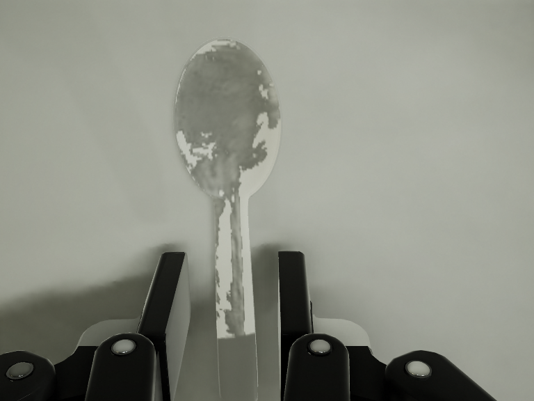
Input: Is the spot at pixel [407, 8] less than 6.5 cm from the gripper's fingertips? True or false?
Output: False
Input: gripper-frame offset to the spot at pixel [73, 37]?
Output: Left by 3.9 cm; up by 6.3 cm; forward by 1.2 cm
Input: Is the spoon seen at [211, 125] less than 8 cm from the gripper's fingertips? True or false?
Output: True
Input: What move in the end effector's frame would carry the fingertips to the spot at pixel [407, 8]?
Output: Right by 4.3 cm; up by 7.0 cm; forward by 1.2 cm
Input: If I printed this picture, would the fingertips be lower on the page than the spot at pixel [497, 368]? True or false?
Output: False
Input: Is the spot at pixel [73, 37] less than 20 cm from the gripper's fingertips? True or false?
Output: True
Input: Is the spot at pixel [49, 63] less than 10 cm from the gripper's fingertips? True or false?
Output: True
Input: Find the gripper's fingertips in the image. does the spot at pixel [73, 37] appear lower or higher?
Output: Higher
